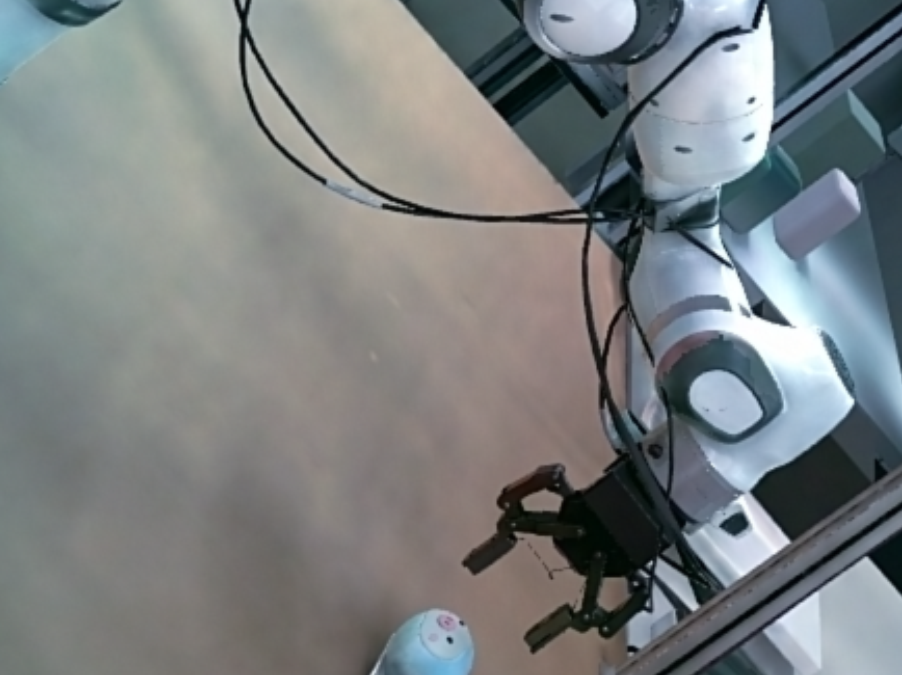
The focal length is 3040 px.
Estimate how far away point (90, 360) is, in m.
2.500
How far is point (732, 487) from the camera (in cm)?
250.5
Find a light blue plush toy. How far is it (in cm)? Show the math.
Location: (433, 669)
Opposite edges: (391, 639), (469, 671)
Apparent size = √((469 - 391)² + (671 - 639)²) = 84 px
Real size ≈ 7.5 cm
Depth = focal length × real size / apparent size = 3040 × 7.5 / 84 = 271.4 cm
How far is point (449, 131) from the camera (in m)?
3.816
